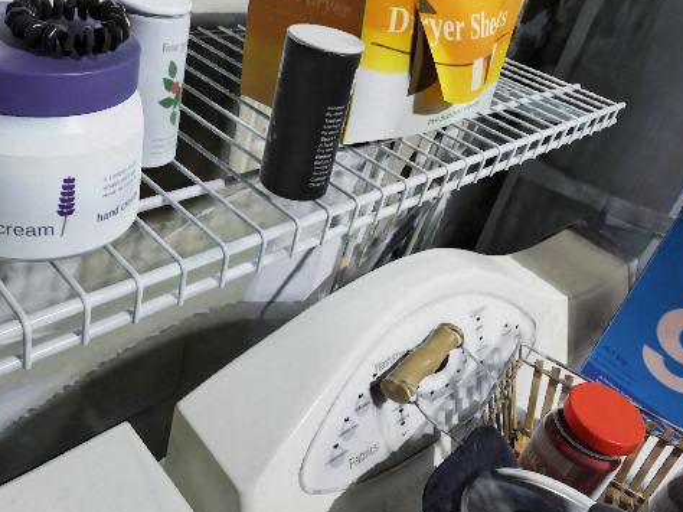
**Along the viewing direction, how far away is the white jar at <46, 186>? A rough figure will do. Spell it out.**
twenty-four centimetres

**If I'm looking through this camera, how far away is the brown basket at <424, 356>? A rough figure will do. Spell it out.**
fifty-five centimetres

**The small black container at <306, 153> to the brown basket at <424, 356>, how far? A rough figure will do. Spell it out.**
twenty-eight centimetres

